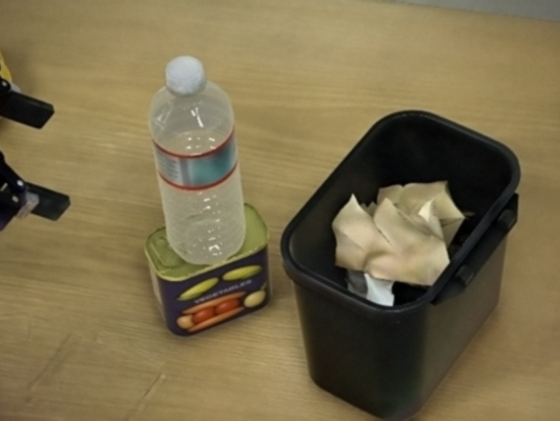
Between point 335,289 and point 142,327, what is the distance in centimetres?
25.4

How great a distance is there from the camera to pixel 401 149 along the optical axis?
1.432 metres

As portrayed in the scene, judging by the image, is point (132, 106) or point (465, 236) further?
point (132, 106)

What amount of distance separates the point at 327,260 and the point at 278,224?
0.159 metres

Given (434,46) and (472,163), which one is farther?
(434,46)

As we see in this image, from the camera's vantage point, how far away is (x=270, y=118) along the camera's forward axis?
1.642 meters

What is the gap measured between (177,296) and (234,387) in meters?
0.088

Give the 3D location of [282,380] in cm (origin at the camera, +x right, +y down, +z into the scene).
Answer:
(0.2, 13.8, 144.8)

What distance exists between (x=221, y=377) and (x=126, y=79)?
0.361 metres

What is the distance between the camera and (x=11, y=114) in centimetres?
131.5

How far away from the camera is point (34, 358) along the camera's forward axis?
1478 millimetres

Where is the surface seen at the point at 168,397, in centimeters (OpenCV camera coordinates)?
(-9.0, 15.1, 144.4)

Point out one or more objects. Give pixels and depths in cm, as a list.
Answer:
- clear water bottle (191, 153): 132.0 cm
- crumpled brown paper (391, 227): 137.0 cm
- tin can (215, 291): 145.0 cm
- black trash bin (364, 340): 132.9 cm

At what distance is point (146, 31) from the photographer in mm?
1728

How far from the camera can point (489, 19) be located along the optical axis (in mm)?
1710

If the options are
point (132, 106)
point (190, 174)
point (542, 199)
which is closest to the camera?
point (190, 174)

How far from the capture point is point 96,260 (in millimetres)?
1543

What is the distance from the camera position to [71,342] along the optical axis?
4.875 feet
